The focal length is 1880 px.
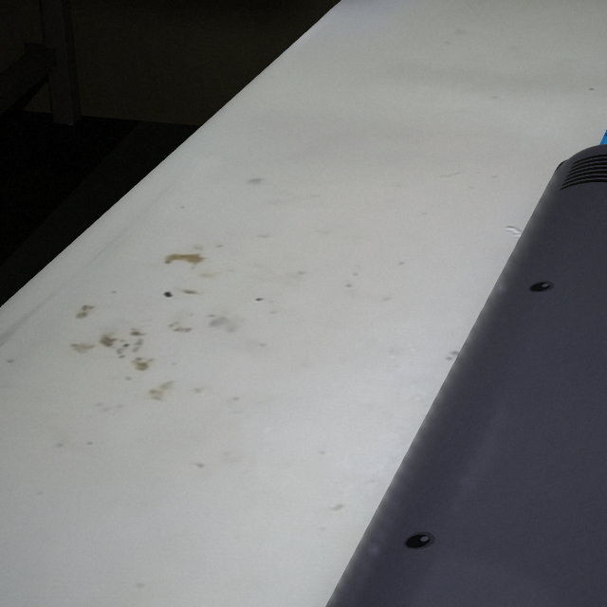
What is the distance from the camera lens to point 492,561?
0.40 metres

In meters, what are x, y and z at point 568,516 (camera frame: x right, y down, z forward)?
(0.058, 0.047, 0.411)

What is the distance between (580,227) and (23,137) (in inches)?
81.10

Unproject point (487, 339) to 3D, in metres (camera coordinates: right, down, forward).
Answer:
(0.048, 0.009, 0.489)

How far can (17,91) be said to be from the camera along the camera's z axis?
2422 mm

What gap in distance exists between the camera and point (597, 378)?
0.46m

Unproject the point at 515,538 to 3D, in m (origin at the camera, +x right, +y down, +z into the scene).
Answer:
(0.046, 0.050, 0.404)

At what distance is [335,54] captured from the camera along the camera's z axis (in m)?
0.73

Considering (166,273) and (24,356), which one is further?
(166,273)

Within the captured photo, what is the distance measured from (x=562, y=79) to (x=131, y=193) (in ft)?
0.58

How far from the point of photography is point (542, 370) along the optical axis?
1.532ft

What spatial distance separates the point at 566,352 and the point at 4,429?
0.488 ft

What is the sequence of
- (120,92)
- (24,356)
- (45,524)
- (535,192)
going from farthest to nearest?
(120,92) → (535,192) → (24,356) → (45,524)

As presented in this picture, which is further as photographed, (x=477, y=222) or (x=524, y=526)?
(x=477, y=222)

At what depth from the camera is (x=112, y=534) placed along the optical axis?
1.484 feet

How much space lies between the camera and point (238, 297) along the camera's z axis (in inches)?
21.97

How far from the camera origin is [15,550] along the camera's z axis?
448mm

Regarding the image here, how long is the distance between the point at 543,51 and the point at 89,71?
188.6 centimetres

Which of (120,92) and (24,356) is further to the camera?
(120,92)

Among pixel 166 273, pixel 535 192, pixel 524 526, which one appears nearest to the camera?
pixel 524 526

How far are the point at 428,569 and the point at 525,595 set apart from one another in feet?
0.07

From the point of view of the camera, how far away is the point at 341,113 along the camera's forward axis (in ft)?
2.24
